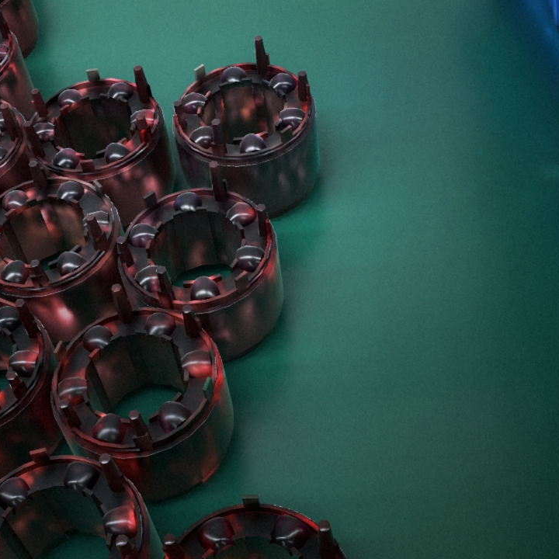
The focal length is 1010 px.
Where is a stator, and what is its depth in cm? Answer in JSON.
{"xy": [91, 369], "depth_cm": 28.9}
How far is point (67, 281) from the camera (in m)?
0.306
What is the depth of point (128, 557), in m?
0.241
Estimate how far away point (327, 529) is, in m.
0.230
